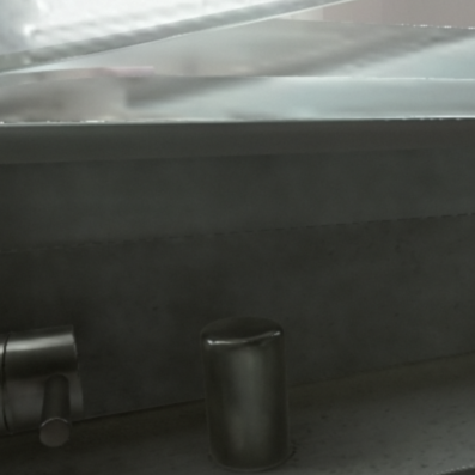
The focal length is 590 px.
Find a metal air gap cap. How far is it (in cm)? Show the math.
Location: (247, 351)
Opposite edges: (241, 316), (248, 468)
Apparent span = √((248 − 241)² + (468 − 316)²) = 152 px
Real span ≈ 7.7 cm
Distance from the camera = focal length × real span / apparent span = 590 × 7.7 / 152 = 29.9 cm
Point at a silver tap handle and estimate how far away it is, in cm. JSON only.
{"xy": [49, 377], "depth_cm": 25.1}
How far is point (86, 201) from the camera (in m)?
0.321
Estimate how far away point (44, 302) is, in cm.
32.5
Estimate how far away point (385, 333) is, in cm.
40.8
